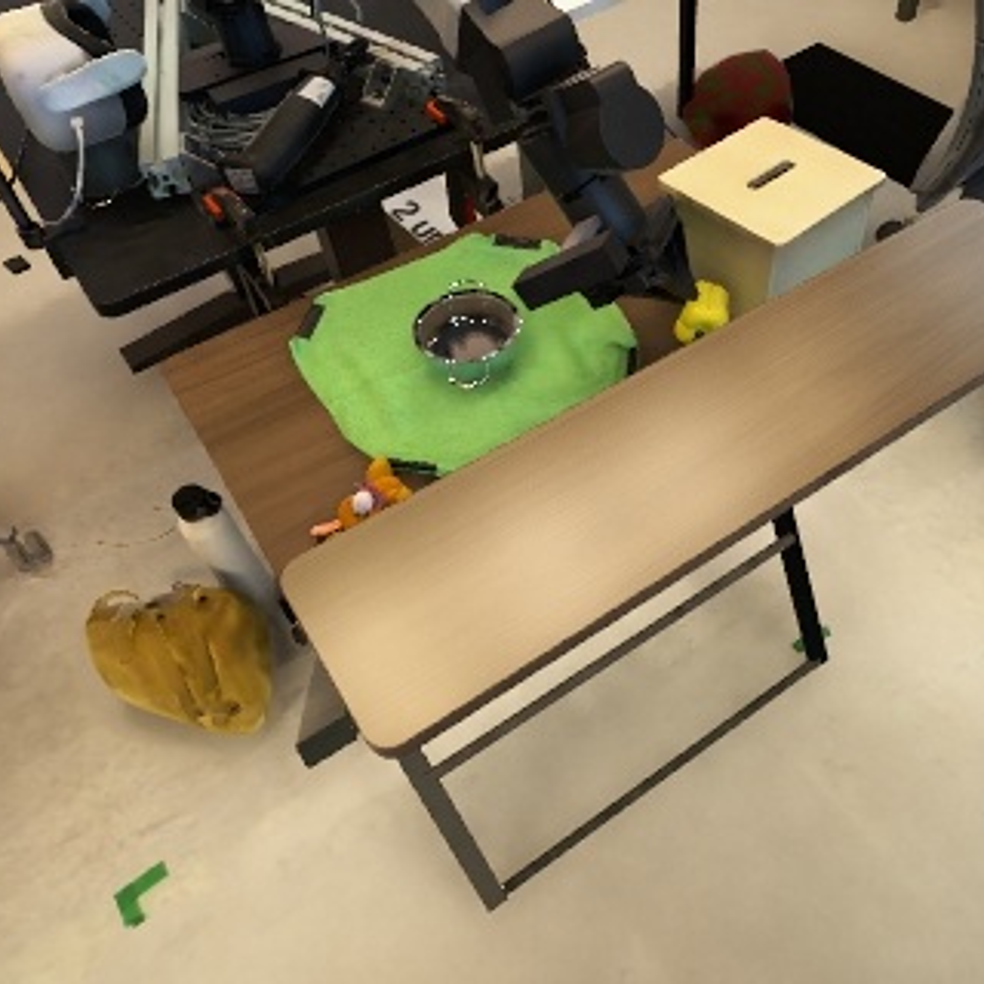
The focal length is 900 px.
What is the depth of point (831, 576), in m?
1.490
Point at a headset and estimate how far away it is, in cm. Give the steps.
Pixel: (72, 69)
Edge pixels: (8, 92), (135, 49)
Size in pixels = sqrt((135 - 8)^2 + (92 - 49)^2) = 134 px
Real size ≈ 12.2 cm
Depth = focal length * real size / size in pixels = 900 * 12.2 / 134 = 81.9 cm
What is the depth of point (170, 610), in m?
1.378
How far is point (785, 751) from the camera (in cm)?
131.5
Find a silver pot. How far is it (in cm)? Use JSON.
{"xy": [447, 330], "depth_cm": 86.7}
